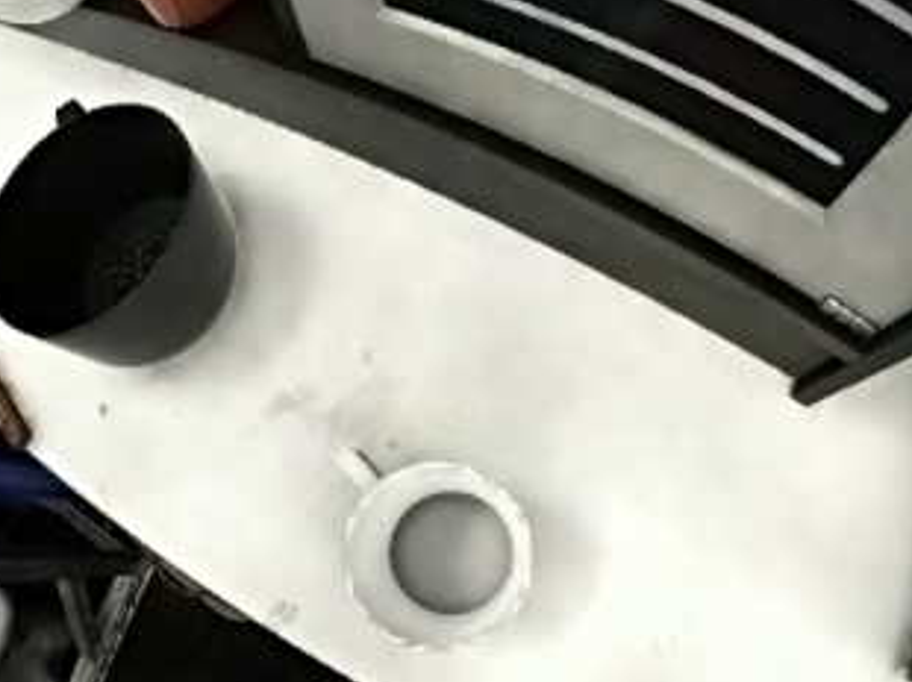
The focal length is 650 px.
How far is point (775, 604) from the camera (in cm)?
29.6
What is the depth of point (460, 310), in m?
0.34
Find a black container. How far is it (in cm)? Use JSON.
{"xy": [54, 251], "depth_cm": 31.9}
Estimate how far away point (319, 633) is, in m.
0.30
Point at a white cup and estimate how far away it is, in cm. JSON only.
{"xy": [439, 586], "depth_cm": 30.0}
